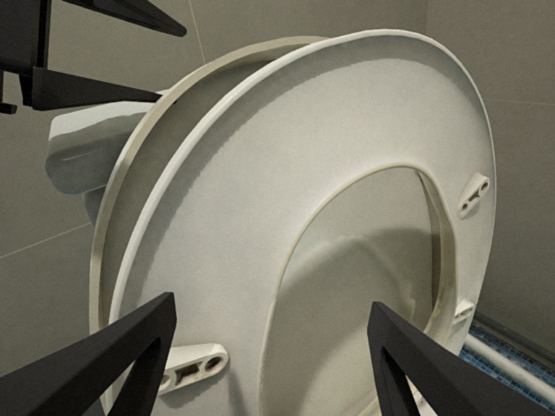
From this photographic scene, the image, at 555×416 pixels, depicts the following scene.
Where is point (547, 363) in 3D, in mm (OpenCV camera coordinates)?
(664, 383, 790)

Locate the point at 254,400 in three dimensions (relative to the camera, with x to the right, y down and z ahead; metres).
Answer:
(-0.014, 0.114, 0.189)

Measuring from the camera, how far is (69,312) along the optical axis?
0.524 m

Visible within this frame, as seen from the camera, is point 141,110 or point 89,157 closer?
point 89,157

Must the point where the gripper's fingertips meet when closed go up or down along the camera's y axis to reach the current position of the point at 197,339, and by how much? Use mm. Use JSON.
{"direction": "down", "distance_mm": 32}

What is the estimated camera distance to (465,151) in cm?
24.0

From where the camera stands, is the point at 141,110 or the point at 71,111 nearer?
the point at 141,110

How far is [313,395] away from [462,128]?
30.8 cm

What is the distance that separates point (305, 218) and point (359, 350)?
0.287 meters

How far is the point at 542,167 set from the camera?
682 mm

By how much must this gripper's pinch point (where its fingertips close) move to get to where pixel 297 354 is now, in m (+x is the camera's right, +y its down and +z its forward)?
(0.022, 0.118, 0.224)

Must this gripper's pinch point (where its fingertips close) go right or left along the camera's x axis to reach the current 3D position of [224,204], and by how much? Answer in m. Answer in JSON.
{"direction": "left", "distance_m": 0.022}

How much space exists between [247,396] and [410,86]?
0.204m

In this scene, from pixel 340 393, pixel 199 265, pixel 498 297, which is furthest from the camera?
pixel 498 297

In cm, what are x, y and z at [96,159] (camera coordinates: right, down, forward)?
(-12.1, -3.2, 21.4)

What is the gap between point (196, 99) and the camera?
226 millimetres

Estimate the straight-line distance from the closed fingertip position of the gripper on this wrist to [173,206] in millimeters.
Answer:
61

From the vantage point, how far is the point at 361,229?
1.101ft

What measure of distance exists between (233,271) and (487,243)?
0.929 ft

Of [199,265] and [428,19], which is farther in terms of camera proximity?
[428,19]

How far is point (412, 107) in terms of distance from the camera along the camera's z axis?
18.8 centimetres

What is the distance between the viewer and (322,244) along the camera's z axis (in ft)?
1.039

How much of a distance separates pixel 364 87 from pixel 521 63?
0.687m

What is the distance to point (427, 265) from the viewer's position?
15.52 inches

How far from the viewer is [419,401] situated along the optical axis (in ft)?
1.279

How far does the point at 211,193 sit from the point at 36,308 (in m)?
0.516

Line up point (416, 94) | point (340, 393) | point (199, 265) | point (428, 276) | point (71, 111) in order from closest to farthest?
point (199, 265) < point (416, 94) < point (340, 393) < point (428, 276) < point (71, 111)
